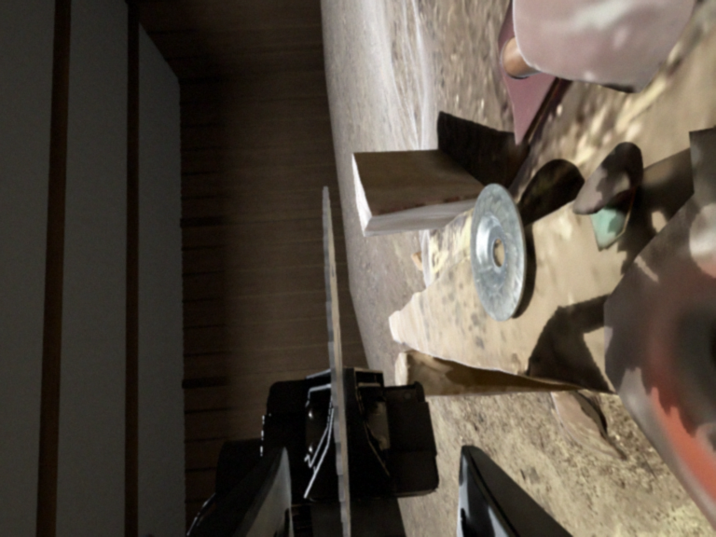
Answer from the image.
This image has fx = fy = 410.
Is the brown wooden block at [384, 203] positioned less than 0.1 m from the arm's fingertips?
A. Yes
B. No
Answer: B
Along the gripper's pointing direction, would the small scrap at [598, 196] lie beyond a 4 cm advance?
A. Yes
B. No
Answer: A
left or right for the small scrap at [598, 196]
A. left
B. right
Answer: B
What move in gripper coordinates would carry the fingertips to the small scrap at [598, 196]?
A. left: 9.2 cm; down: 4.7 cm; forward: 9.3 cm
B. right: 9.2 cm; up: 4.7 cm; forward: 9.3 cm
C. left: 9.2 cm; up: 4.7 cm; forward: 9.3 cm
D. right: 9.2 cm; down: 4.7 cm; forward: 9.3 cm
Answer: B
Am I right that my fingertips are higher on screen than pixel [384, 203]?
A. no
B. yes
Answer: A
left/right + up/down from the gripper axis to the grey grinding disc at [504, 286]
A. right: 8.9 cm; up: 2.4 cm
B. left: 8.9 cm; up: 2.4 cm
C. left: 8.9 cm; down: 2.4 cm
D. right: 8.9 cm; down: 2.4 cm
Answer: D
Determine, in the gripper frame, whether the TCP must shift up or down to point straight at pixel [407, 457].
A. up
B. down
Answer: B
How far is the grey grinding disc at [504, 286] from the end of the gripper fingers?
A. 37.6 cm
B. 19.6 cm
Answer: B
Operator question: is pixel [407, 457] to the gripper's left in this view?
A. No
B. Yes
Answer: A
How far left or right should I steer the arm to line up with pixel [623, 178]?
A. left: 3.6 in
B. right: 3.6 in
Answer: B
